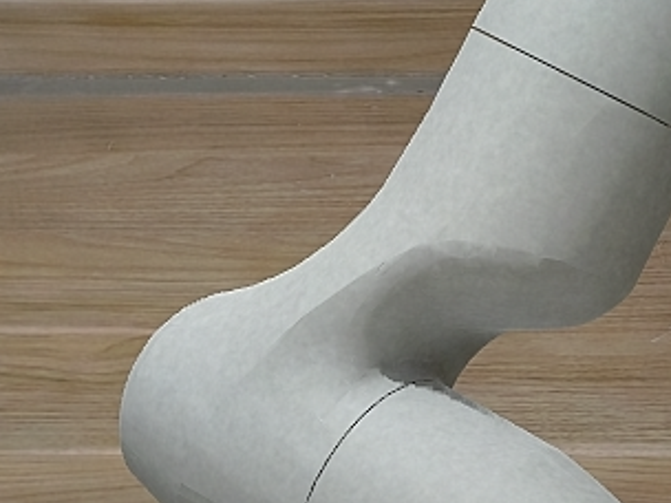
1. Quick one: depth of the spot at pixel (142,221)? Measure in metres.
2.27 m
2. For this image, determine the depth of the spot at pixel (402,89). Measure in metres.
2.38 m
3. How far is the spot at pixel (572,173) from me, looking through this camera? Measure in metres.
1.51 m
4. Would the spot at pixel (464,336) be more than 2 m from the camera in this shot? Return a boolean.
False
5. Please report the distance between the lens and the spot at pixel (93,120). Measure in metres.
2.35 m
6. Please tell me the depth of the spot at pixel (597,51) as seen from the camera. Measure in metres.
1.51 m
